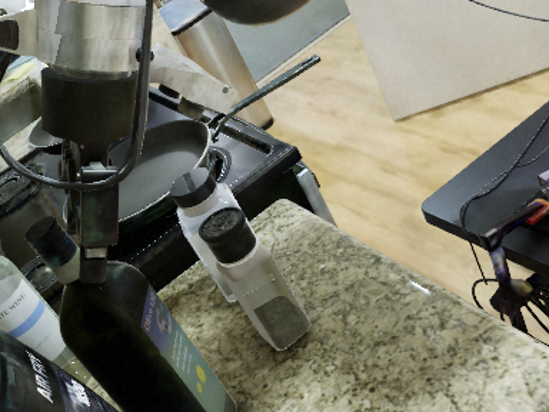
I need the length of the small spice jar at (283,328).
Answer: close to 176 mm
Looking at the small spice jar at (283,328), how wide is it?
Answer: My estimate is 57 mm.
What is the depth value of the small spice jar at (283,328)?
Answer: Its depth is about 723 mm.
